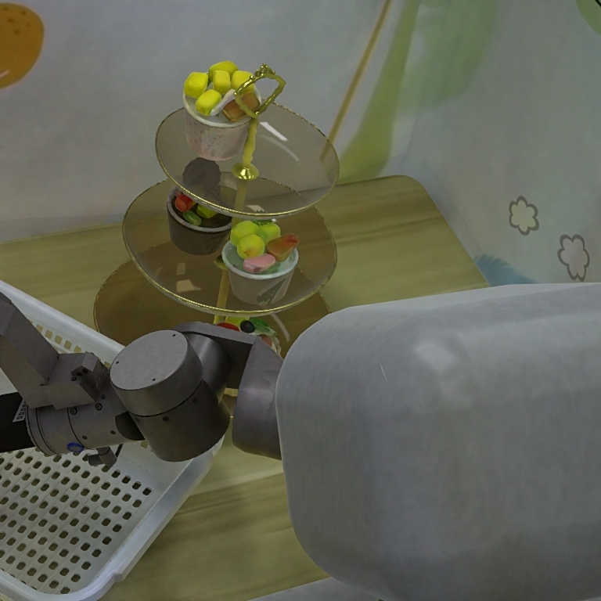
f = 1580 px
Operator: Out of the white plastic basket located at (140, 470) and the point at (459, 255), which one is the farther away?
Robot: the point at (459, 255)
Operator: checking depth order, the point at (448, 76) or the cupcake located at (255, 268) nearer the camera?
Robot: the cupcake located at (255, 268)
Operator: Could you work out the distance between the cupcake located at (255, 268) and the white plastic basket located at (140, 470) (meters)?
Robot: 0.20 m
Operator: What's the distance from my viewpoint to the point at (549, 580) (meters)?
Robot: 0.57 m
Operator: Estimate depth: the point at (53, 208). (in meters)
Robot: 1.60 m
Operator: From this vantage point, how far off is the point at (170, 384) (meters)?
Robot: 1.16 m
